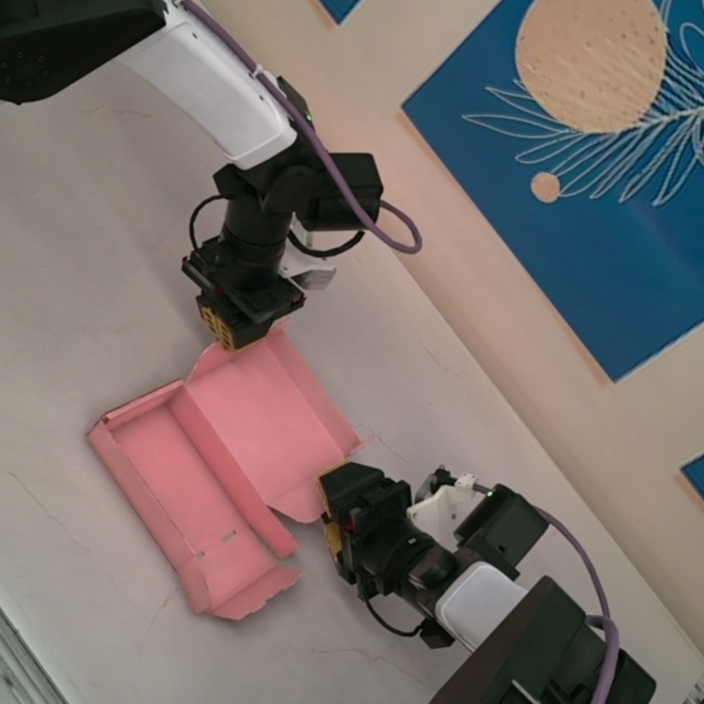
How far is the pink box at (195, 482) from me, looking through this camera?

114.5 centimeters

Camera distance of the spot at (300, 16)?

150.1 centimeters

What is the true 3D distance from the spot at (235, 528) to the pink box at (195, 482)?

5.8 centimeters

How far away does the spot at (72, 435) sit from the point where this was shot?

109.5 centimeters

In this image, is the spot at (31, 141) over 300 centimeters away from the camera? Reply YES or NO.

NO

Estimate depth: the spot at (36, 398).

109.3 centimeters

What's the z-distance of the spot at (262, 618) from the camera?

111.2 centimeters

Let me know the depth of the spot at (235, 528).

114.6 centimeters

